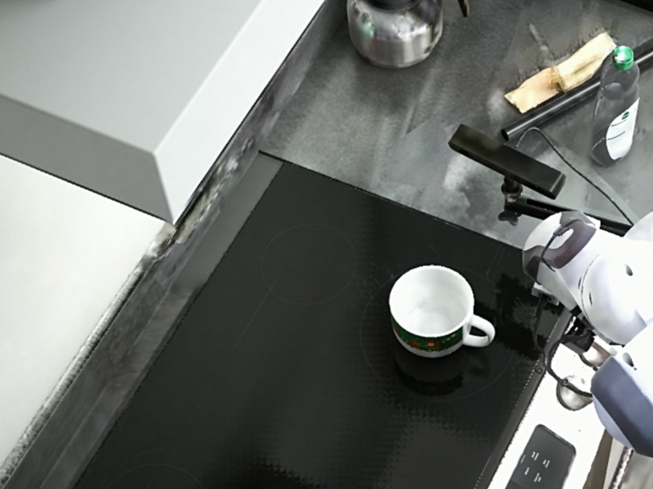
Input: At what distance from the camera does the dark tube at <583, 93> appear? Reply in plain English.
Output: The depth at the dark tube at <583, 93> is 2.41 m.
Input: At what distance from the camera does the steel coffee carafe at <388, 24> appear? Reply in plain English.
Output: The depth at the steel coffee carafe at <388, 24> is 2.41 m.
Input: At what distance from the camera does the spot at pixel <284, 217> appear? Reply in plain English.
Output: The depth at the spot at pixel <284, 217> is 2.35 m.
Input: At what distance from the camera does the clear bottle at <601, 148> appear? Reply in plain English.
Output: The depth at the clear bottle at <601, 148> is 2.30 m.
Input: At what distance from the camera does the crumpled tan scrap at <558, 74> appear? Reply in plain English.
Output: The depth at the crumpled tan scrap at <558, 74> is 2.45 m.
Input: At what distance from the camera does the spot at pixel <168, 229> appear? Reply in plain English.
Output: The depth at the spot at pixel <168, 229> is 2.24 m.
